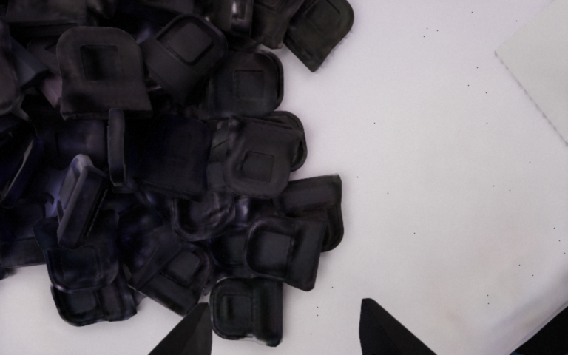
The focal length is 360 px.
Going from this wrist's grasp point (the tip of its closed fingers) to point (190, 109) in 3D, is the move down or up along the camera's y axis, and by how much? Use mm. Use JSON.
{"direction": "up", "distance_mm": 82}

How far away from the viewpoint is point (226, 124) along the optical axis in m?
0.21

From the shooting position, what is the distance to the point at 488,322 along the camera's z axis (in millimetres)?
227

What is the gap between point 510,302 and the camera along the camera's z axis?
22.7 centimetres

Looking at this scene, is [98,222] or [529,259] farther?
[529,259]

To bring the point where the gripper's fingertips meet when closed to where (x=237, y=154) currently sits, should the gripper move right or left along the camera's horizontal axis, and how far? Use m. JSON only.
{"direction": "left", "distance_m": 0.027}

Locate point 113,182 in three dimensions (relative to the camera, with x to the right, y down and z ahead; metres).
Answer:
(-0.082, 0.002, 0.173)

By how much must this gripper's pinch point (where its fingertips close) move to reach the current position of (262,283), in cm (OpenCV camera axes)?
(-1.3, 2.1, 10.6)

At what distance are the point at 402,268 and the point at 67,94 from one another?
21.2 cm

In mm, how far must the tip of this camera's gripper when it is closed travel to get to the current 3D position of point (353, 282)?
128

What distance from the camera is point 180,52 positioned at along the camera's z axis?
18.9 centimetres

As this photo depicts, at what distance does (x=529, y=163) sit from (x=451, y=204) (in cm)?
5.5

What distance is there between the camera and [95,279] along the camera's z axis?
0.21m

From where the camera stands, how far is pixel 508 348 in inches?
9.14

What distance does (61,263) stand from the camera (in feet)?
0.67

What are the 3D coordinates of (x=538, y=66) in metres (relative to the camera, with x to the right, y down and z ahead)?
(0.156, -0.068, 0.219)

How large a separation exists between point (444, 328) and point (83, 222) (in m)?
0.22

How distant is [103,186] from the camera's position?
17.9 centimetres

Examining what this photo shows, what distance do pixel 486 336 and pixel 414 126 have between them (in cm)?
14.1

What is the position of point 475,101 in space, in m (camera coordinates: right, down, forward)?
(0.119, -0.047, 0.222)

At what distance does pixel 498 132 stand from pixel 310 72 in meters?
0.12

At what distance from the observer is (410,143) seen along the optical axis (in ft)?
0.73

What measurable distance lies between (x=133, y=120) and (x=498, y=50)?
223 millimetres

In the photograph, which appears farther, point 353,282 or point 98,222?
point 353,282
